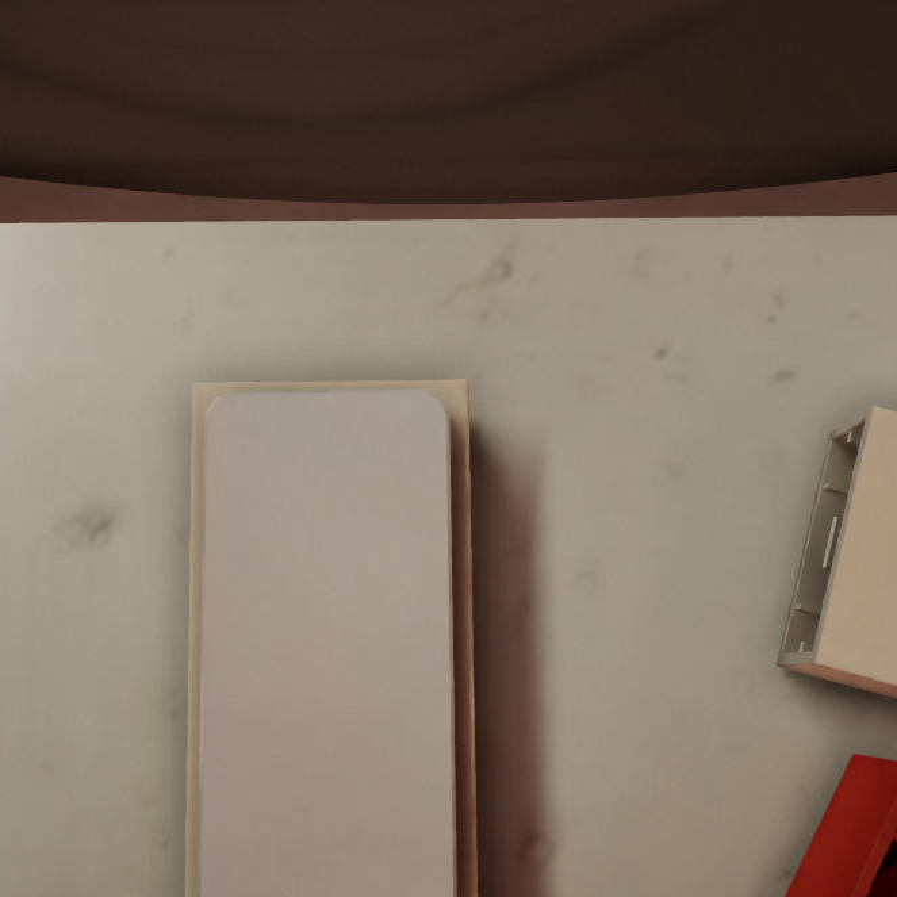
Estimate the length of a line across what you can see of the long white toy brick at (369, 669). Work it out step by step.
Actual size ~ 3.2 cm
Opposite edges: (188, 671), (473, 668)
Apparent size = sqrt((473 - 188)**2 + (671 - 668)**2) = 285 px
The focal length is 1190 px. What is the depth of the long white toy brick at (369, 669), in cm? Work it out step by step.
Depth = focal length * actual size / apparent size = 1190 * 3.2 / 285 = 13.4 cm
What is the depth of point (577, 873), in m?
0.148
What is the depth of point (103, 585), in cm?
15.2
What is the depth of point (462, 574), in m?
0.134
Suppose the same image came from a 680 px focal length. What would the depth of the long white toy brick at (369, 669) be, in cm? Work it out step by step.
Depth = focal length * actual size / apparent size = 680 * 3.2 / 285 = 7.6 cm
